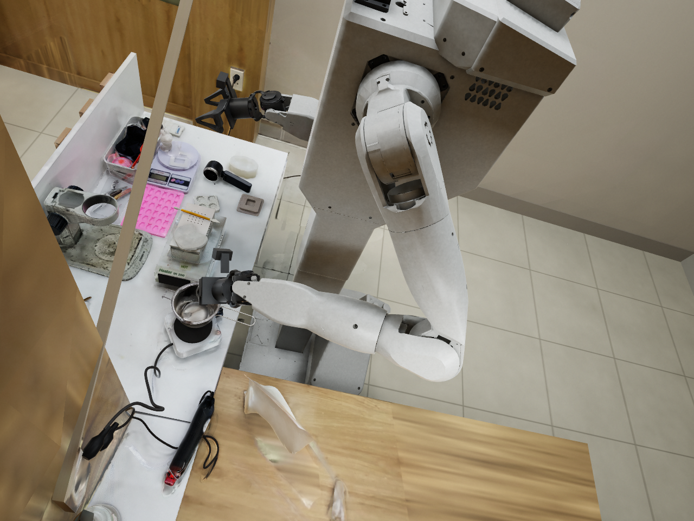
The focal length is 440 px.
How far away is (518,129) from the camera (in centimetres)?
85.6

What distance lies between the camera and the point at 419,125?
694 millimetres

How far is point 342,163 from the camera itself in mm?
968

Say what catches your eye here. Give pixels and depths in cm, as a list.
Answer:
- black cloth (132, 145): 153.6 cm
- lilac kitchen scale (166, 178): 154.9 cm
- steel pot (188, 299): 127.4 cm

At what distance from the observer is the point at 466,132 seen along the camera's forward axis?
2.860ft

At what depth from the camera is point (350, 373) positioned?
1.750 metres

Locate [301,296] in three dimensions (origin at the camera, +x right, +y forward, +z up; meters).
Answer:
(-0.096, 0.928, -0.074)

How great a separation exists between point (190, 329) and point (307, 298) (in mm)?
487

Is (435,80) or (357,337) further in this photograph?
(357,337)

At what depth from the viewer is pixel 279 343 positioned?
6.044ft

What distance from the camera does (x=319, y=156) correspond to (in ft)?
3.142

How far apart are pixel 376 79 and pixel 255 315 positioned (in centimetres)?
137.5

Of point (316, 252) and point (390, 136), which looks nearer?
point (390, 136)

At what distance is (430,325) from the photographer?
0.880 m

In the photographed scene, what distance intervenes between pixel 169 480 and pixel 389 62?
3.401 feet

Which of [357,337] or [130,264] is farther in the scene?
[130,264]

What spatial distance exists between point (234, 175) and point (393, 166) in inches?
40.25

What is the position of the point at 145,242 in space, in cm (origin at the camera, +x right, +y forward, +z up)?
(-63.5, 139.4, 5.5)
